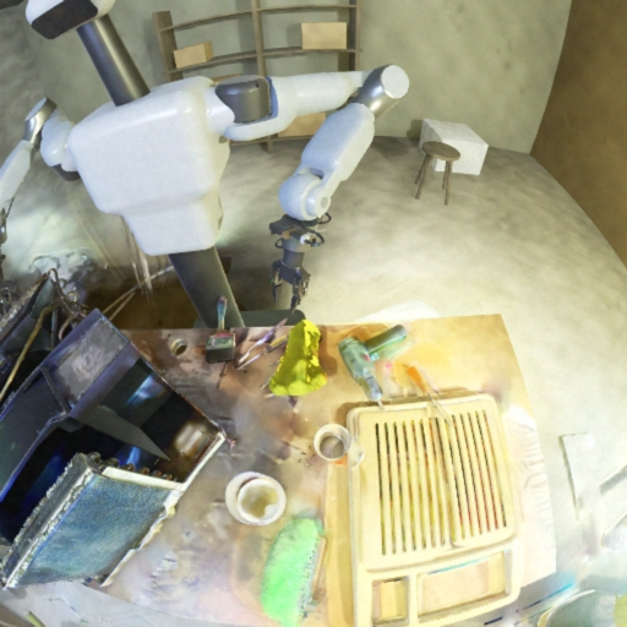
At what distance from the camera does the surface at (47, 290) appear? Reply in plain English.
The range from the camera to the surface at (47, 290) is 49.7 cm.

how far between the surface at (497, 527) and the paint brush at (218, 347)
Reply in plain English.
From the surface at (497, 527) to the paint brush at (218, 347) it is 80.8 cm.

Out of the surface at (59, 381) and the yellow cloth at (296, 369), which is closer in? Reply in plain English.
Measured from the camera, the closer of the surface at (59, 381) and the yellow cloth at (296, 369) is the surface at (59, 381).

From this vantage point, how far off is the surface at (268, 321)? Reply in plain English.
The camera is separated from the surface at (268, 321) by 146.5 cm.

